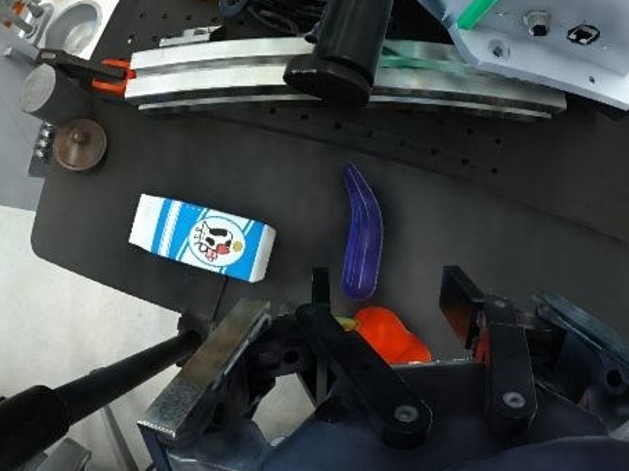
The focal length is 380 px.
The forward distance from the fingertips along the gripper's pointing direction to the point at (247, 193) is twelve centimetres.
The forward distance from the fingertips along the gripper's pointing direction to the purple eggplant at (366, 273) is seven centimetres.
The forward distance from the fingertips along the gripper's pointing direction to the milk carton at (169, 232) is seven centimetres.
The forward distance from the fingertips along the gripper's pointing direction to the black cylinder at (337, 38) is six centimetres.
The forward distance from the fingertips along the gripper's pointing direction to the point at (538, 27) is four centimetres.
